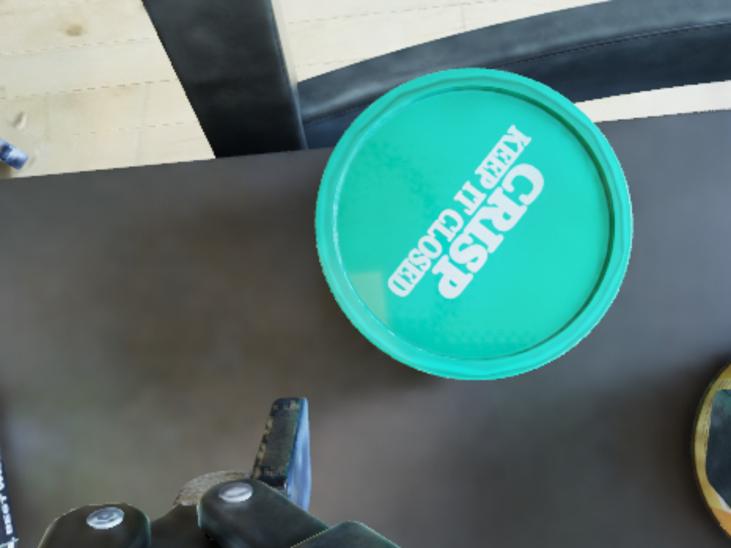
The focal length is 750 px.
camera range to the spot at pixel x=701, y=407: 10.1 inches
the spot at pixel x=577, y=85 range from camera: 13.1 inches
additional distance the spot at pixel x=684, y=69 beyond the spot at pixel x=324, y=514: 3.0 inches
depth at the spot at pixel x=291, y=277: 10.6 inches
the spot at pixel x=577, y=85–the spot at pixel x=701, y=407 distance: 6.0 inches
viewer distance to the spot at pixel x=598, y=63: 12.5 inches
